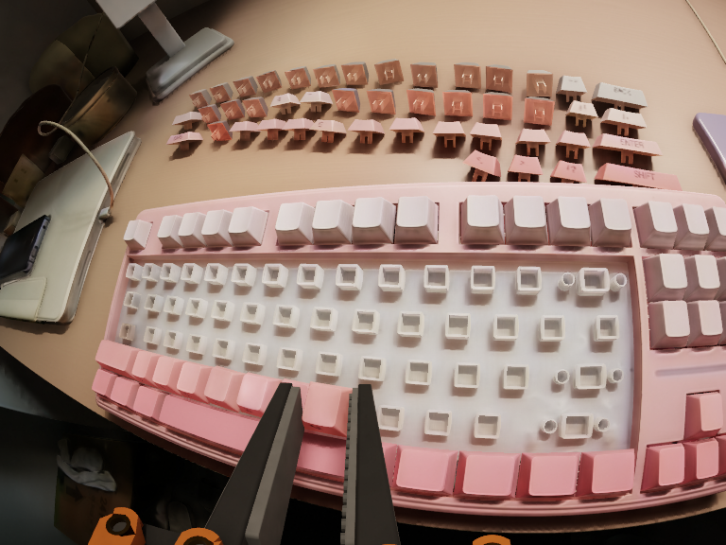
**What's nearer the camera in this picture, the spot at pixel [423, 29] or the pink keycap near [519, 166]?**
The pink keycap near [519, 166].

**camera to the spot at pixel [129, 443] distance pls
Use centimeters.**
Approximately 74.9 centimeters.

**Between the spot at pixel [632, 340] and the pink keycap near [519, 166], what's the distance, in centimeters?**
Approximately 10.1 centimeters.

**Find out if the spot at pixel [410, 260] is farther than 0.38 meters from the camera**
No.

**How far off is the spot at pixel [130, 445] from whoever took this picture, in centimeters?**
Approximately 74.5 centimeters.

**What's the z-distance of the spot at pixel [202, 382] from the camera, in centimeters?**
Approximately 15.0 centimeters.

